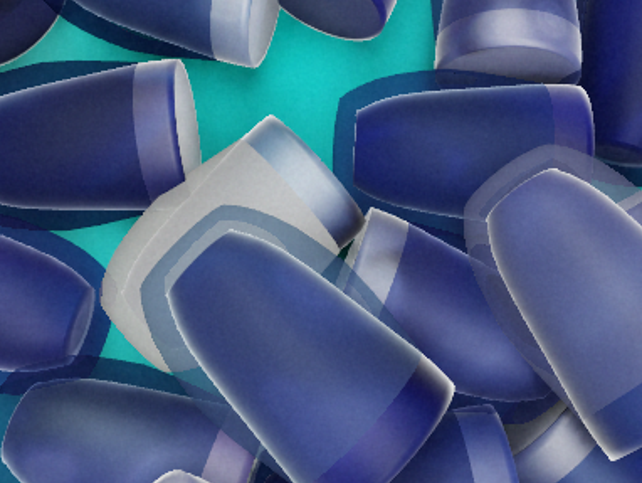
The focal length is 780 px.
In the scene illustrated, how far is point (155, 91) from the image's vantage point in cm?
17.8

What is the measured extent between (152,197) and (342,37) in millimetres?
72

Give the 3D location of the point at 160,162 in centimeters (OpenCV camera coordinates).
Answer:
(-3.7, -1.8, 17.8)

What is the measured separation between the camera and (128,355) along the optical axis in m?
0.203

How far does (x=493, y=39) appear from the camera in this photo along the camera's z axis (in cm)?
18.2

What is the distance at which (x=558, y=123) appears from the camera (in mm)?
179

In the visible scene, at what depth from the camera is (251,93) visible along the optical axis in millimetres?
216

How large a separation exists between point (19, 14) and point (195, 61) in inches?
1.84

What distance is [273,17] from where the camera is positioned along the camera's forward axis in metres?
0.211

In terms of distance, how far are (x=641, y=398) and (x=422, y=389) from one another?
39mm

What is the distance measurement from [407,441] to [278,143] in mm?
72

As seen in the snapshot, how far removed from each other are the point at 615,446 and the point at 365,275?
60 millimetres

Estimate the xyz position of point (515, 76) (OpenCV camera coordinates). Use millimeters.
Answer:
(49, -42, 197)

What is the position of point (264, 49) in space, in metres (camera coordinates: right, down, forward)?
(-0.015, -0.052, 0.211)

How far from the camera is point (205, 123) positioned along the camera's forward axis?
0.214 m

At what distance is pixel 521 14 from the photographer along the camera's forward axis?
18.2cm

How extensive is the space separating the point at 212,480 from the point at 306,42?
12.0cm

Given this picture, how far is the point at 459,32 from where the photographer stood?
188 mm
